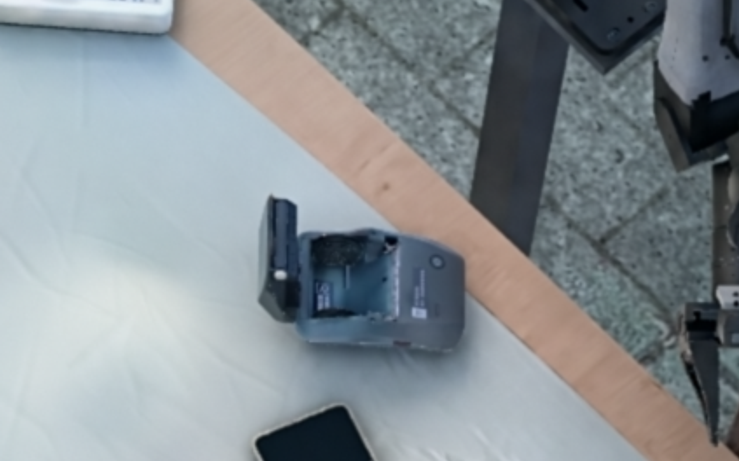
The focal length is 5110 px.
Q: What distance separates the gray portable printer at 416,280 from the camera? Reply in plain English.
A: The depth of the gray portable printer at 416,280 is 377 centimeters.
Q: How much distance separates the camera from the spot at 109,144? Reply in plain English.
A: The distance between the lens and the spot at 109,144 is 385 centimeters.
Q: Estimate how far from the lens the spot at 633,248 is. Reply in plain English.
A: Looking through the camera, the spot at 633,248 is about 442 centimeters away.
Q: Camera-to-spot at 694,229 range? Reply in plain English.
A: Along the camera's viewing axis, the spot at 694,229 is 443 centimeters out.
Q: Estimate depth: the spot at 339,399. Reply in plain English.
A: The distance from the camera to the spot at 339,399 is 376 centimeters.
